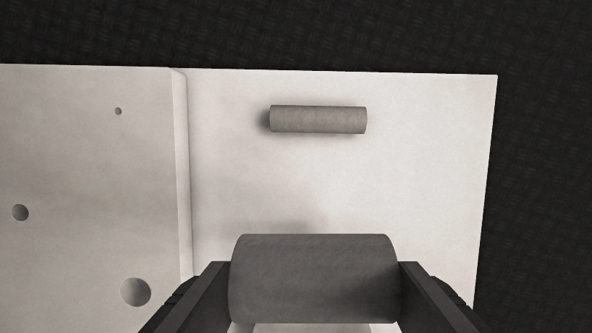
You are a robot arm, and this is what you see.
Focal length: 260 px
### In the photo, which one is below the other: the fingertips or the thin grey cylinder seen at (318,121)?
the fingertips

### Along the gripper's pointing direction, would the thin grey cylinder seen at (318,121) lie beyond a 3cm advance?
yes

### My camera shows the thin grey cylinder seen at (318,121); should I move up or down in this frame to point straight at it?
up

